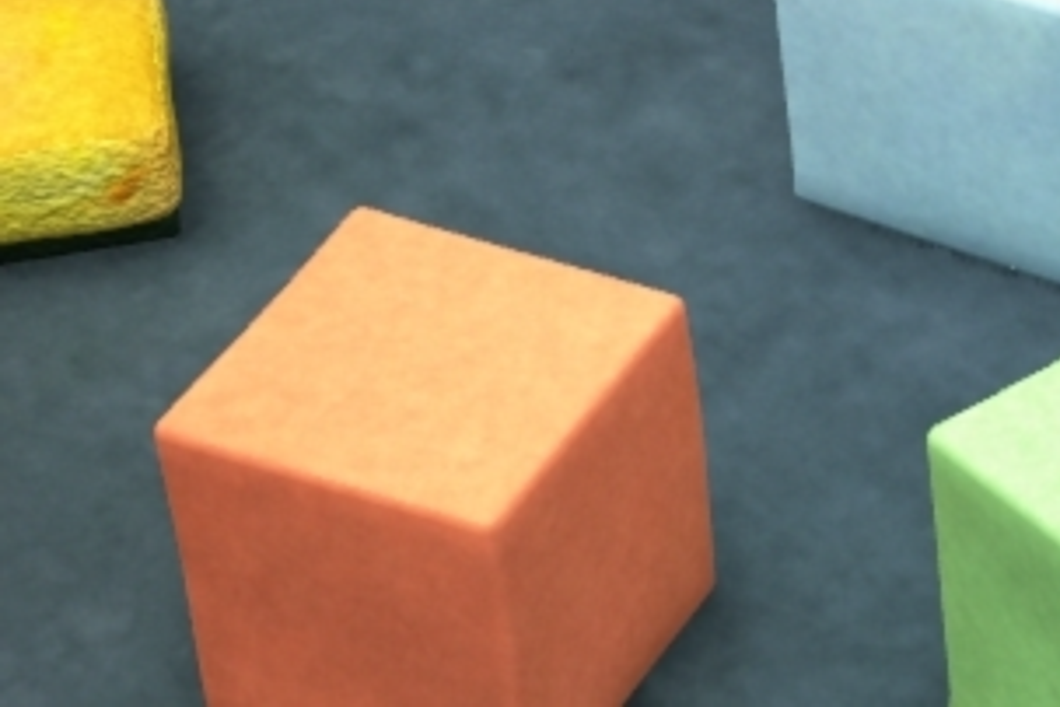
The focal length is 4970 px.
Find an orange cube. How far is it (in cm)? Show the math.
Position in the image: (467, 449)
Edges: (160, 456), (705, 456)
Span in pixels = 705 - 160 = 545 px
Physical span ≈ 10.1 cm
Depth = focal length · physical span / span in pixels = 4970 · 10.1 / 545 = 92.1 cm
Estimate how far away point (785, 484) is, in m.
0.956
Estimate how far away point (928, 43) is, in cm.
98.0
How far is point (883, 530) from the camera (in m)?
0.944
